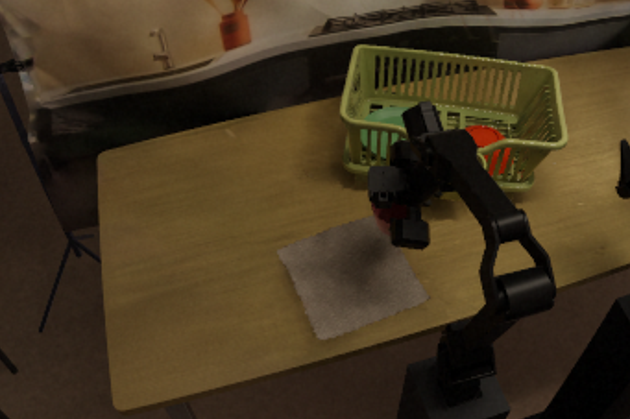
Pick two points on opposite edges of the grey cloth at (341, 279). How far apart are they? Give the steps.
Real span ≈ 22.2 cm
Edge pixels: (301, 299), (402, 251)
Span in pixels = √((402 − 301)² + (299 − 251)²) = 112 px
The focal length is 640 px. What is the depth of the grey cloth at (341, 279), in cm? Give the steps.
Distance = focal length × real span / span in pixels = 640 × 22.2 / 112 = 126.9 cm
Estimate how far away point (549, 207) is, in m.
1.309
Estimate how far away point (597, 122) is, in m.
1.484
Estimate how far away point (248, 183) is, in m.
1.373
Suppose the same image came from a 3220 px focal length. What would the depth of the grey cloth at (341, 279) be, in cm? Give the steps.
Distance = focal length × real span / span in pixels = 3220 × 22.2 / 112 = 638.2 cm
